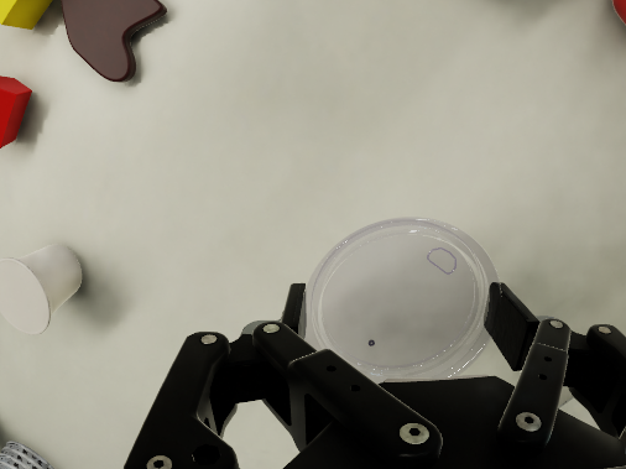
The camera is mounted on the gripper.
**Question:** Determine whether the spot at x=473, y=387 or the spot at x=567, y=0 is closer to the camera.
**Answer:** spot at x=473, y=387

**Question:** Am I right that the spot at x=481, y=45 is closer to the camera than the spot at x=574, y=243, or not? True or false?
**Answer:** True.

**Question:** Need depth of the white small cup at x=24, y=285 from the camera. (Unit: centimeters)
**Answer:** 16.6

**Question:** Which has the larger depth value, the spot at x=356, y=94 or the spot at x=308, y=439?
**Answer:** spot at x=356, y=94

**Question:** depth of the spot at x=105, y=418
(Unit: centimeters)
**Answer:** 25.5

